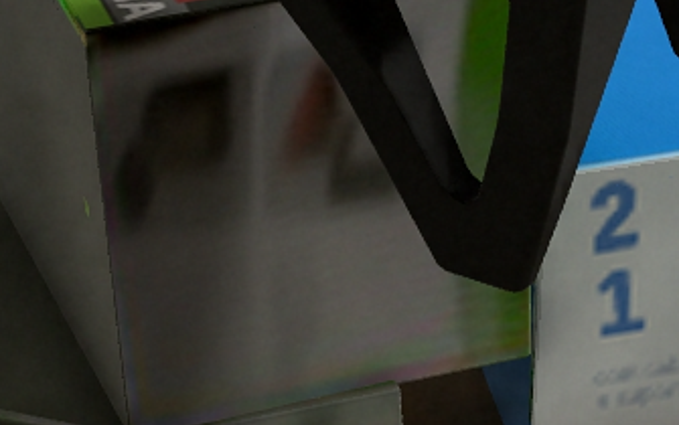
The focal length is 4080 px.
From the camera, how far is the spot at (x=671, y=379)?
The depth is 737 mm.
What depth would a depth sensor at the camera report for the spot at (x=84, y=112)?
Around 673 mm.
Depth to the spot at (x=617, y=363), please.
733 mm from the camera.
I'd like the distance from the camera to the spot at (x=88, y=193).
Around 685 mm.
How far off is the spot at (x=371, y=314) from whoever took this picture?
699 mm, roughly.
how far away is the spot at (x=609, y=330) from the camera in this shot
The spot at (x=609, y=330) sits about 730 mm away.
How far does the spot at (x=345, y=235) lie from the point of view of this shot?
Close to 691 mm.
